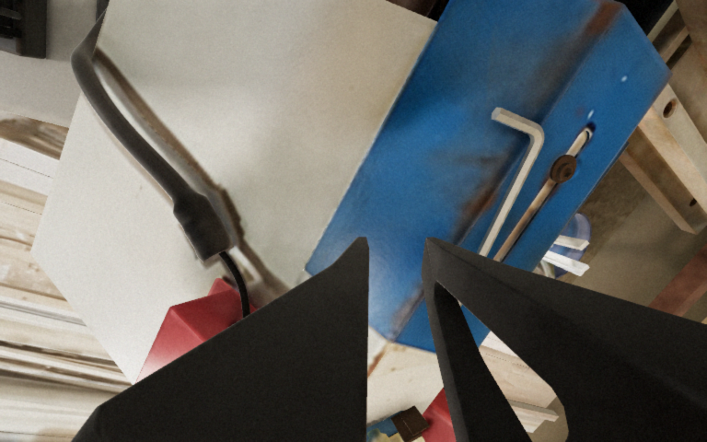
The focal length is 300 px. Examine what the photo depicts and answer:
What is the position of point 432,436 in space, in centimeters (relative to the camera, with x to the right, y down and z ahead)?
(5.8, 15.7, 21.8)

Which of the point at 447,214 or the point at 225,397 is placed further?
the point at 447,214

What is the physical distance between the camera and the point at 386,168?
159 mm

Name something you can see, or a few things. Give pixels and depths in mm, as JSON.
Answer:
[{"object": "hex key", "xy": [488, 240], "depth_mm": 146}]

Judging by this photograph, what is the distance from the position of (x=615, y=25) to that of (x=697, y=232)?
0.325 meters

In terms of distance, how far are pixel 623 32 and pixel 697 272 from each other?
2.998ft

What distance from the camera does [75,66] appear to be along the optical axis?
23.9 centimetres

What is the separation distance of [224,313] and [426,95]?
0.544ft

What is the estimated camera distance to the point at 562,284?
1.80 inches

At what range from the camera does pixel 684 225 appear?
30.8 centimetres

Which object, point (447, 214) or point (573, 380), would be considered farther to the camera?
point (447, 214)

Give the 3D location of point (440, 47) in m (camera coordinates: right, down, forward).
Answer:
(0.043, -0.086, 0.148)

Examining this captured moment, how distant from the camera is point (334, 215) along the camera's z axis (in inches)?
6.75

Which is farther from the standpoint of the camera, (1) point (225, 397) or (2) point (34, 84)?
(2) point (34, 84)

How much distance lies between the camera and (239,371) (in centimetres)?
2.4

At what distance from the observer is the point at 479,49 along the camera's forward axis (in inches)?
5.58

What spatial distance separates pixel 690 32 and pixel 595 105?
0.165 m

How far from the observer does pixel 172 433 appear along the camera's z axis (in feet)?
0.059
